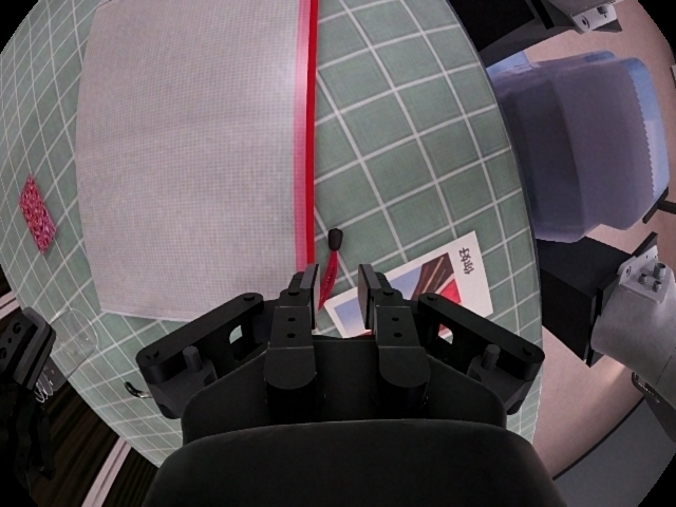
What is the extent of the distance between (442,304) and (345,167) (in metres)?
0.129

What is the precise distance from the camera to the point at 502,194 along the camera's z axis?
0.205 m

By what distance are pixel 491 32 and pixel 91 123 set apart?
0.460 m

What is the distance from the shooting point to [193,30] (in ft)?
0.472

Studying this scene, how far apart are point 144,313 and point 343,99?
0.873ft

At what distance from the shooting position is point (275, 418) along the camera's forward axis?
51 mm

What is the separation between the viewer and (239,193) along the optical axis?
190 millimetres

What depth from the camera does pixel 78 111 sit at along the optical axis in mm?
150

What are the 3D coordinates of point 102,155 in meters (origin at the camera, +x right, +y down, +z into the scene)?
(-0.213, -0.089, 0.168)

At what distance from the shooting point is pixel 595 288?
265 mm

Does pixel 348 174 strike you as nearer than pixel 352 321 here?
Yes

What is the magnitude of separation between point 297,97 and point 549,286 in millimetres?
469

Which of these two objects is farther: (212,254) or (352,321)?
(352,321)

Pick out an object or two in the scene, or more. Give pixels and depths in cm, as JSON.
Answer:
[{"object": "pink patterned rectangle", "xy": [40, 220], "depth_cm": 17.7}]

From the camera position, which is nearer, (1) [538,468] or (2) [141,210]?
(1) [538,468]

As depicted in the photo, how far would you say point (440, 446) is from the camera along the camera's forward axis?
0.021 metres

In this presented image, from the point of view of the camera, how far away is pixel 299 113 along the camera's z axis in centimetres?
17.6

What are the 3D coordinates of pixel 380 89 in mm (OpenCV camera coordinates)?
(32, -123, 175)
